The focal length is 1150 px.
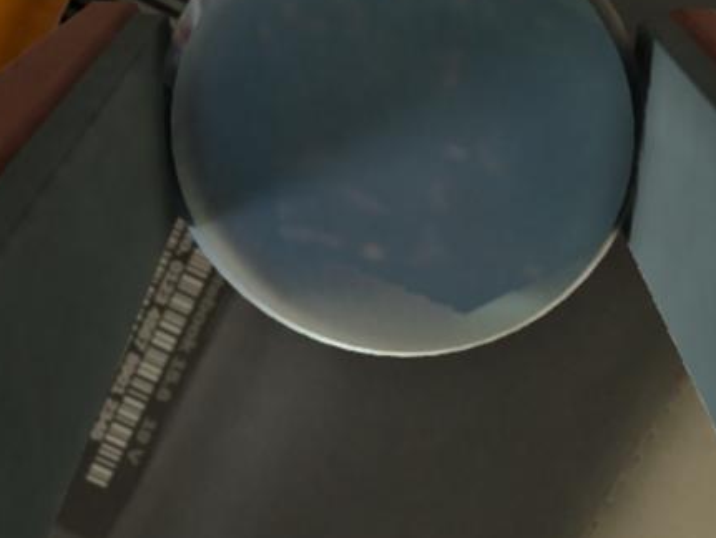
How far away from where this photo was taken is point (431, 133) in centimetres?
10.0

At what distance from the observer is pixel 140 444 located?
0.162 m

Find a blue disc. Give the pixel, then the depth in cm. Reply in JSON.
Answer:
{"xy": [444, 85], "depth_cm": 9.8}

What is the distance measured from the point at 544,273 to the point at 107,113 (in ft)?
0.146

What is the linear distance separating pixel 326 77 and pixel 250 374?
0.070 metres

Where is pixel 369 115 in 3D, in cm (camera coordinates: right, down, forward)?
(0.1, -1.3, 10.0)

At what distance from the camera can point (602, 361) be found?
16.0cm

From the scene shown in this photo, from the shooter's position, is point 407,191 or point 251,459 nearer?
point 407,191

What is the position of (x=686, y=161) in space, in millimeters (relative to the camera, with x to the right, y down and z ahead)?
(25, -8, 86)

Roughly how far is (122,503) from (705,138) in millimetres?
110

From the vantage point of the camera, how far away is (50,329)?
6.6cm

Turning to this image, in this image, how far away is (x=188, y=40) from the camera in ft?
0.319

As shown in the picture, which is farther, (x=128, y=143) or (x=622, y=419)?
(x=622, y=419)

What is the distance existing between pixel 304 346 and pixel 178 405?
20 mm

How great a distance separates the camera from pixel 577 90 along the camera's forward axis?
3.87 inches

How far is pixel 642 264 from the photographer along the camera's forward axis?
10.0 cm

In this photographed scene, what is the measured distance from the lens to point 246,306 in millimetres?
158
